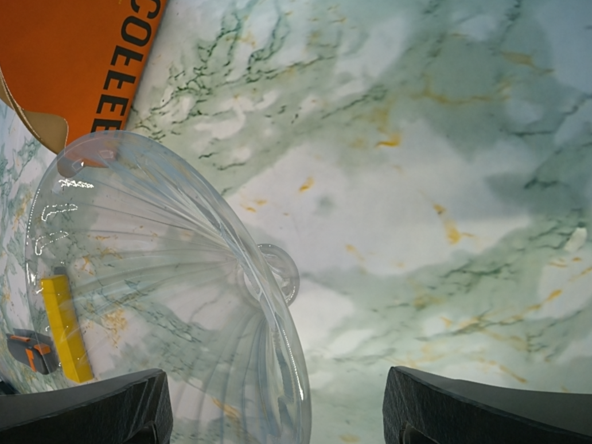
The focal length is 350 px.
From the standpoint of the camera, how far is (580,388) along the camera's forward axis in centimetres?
10.0

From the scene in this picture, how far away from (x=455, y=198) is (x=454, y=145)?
0.063 feet

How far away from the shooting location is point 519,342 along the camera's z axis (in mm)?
112

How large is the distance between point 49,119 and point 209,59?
0.085 meters

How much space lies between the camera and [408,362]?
13.1 cm

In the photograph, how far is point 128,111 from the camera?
0.592ft

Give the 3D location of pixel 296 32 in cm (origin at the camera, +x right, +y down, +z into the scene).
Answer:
(0.1, -8.3, 13.7)

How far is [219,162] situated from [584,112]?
6.28 inches

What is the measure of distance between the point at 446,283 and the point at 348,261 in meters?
0.040

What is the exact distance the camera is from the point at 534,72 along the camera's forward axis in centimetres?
9.9

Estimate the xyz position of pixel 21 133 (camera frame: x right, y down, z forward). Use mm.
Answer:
(-274, -87, 261)

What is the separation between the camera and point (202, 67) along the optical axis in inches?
6.26

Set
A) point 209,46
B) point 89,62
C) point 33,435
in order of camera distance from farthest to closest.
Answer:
point 209,46
point 89,62
point 33,435

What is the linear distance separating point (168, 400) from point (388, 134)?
114 millimetres

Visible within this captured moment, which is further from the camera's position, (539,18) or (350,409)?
(350,409)

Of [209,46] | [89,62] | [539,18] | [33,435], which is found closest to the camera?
[33,435]

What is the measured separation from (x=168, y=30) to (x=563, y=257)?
8.70 inches

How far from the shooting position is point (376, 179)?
13.0 centimetres

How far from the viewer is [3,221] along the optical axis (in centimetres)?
29.9

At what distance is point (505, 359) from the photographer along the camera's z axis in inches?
4.50

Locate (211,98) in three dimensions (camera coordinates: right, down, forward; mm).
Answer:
(-41, -60, 158)

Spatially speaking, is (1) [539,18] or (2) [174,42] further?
(2) [174,42]
